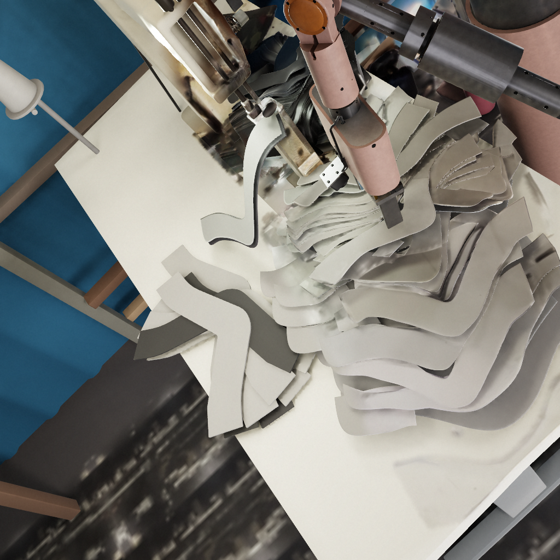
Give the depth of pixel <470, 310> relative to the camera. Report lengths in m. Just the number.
0.837

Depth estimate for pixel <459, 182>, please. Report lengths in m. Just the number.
0.924

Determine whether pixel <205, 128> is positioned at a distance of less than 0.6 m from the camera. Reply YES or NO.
NO

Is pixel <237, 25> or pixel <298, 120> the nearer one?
pixel <237, 25>

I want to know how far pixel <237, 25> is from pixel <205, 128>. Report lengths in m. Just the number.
0.445

